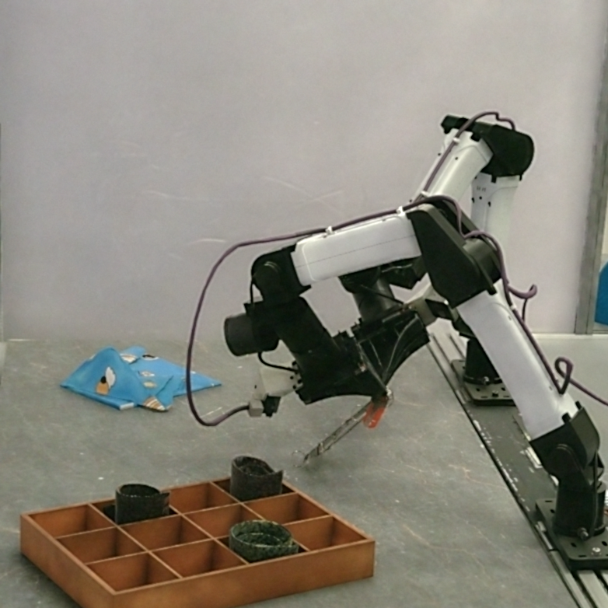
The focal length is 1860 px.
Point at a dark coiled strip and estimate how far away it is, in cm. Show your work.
Location: (267, 483)
Opposite edges: (230, 478), (282, 480)
Size in the image = sqrt((282 - 230)**2 + (480 - 478)**2) = 52 px
Actual size ~ 6.8 cm
Distance = focal length * actual size / size in the image = 1860 * 6.8 / 52 = 243.2 cm
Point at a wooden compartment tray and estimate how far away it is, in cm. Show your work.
Location: (138, 589)
Opposite edges: (49, 577), (350, 523)
Size in the image = sqrt((350 - 49)**2 + (577 - 523)**2) = 306 px
Actual size ~ 36.9 cm
Distance = focal length * actual size / size in the image = 1860 * 36.9 / 306 = 224.3 cm
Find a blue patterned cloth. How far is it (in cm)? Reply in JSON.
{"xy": [98, 375], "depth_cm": 280.6}
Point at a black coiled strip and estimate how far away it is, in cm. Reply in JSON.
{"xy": [125, 508], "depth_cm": 223.8}
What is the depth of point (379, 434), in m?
2.729
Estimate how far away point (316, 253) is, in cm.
236.8
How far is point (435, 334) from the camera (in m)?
3.232
